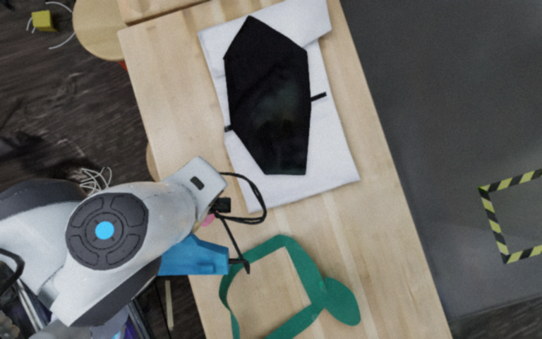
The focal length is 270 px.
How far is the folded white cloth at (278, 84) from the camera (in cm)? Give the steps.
Actual size ≈ 50.2 cm
Edge pixels: (260, 10), (306, 196)
Size in pixels = √((306 − 260)² + (196 − 10)²) = 192 px
Depth = focal length × actual size / size in pixels = 270 × 50.2 / 192 = 70.6 cm
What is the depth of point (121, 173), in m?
1.737
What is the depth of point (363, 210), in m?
0.695
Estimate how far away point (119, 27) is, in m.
1.036
